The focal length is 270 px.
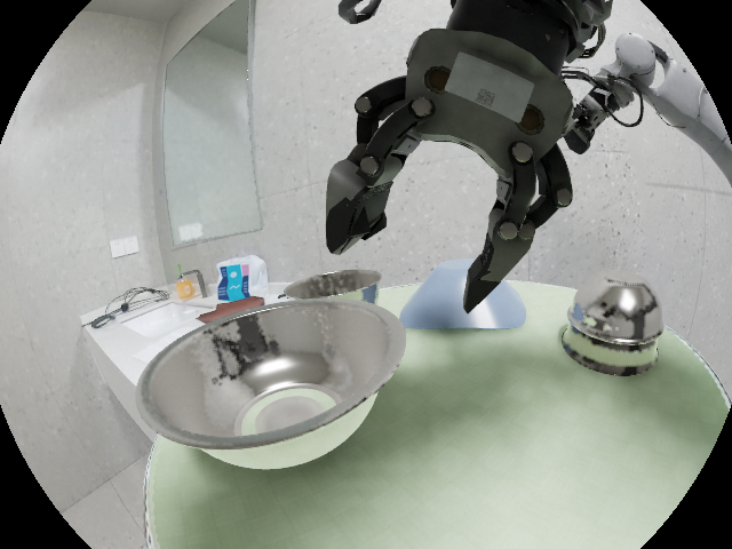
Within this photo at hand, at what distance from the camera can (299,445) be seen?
11.3 cm

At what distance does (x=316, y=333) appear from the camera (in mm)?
274

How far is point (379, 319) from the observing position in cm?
21.6

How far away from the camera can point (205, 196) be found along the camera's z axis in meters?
1.00

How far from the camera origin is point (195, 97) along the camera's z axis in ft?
2.95

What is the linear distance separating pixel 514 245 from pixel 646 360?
0.22 meters

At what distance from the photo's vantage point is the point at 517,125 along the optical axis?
0.270 feet

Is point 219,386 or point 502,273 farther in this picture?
point 219,386

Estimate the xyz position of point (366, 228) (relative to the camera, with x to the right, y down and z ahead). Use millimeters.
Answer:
(0, -21, 118)

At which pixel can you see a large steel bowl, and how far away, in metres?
(251, 344), 0.262 metres

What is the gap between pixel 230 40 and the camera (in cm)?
74.5

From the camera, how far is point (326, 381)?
0.807 feet

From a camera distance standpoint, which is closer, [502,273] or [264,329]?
[502,273]

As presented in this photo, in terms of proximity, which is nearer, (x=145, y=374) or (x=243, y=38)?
(x=145, y=374)

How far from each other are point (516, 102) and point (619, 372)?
0.814 ft

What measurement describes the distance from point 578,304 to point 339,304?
0.809 feet

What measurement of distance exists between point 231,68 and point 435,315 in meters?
1.20

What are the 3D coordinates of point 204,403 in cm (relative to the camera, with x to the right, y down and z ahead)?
(-14.5, 11.5, 19.0)
